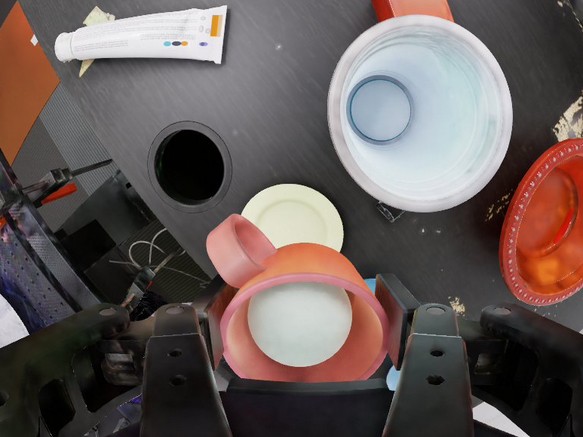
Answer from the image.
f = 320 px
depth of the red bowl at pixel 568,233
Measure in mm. 266
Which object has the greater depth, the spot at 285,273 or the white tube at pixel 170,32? white tube at pixel 170,32
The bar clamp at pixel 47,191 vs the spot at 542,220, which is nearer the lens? spot at 542,220
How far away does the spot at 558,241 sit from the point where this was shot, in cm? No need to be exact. 27
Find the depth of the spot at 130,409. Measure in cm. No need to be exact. 42
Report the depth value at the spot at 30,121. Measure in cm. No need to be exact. 104
